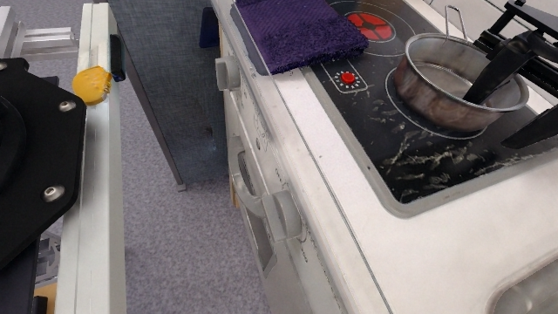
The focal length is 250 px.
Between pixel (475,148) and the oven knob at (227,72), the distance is 24.2 cm.
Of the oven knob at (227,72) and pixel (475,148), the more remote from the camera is the oven knob at (227,72).
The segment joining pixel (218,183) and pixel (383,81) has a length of 71.2 cm.
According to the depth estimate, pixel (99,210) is 12.8 cm from the camera.
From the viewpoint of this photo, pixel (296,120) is 18.5 cm away.
